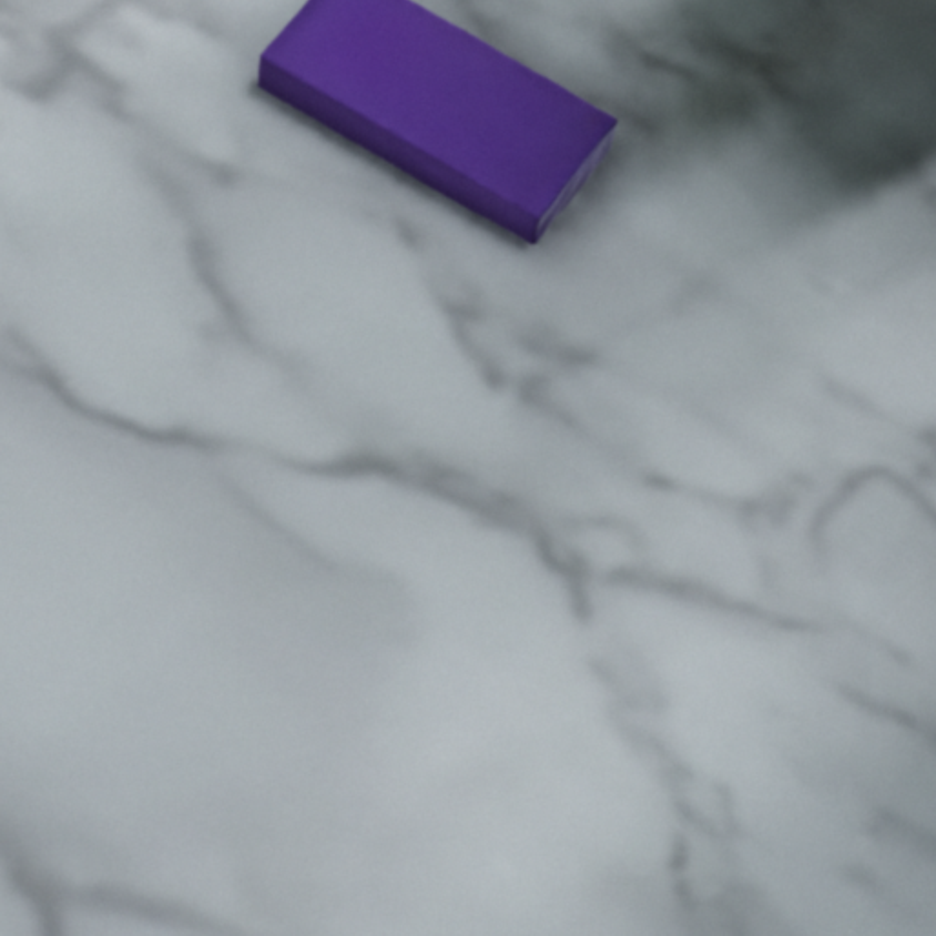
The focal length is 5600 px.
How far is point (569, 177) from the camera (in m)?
0.72
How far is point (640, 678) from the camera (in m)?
0.68
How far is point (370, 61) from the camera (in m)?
0.72
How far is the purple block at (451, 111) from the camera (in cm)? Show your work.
Real size ≈ 4.4 cm
Endpoints: (291, 18), (582, 187)
Apparent size = √((582 − 291)² + (187 − 18)²) = 337 px
Distance from the camera = focal length × real size / apparent size = 5600 × 4.4 / 337 = 73.1 cm
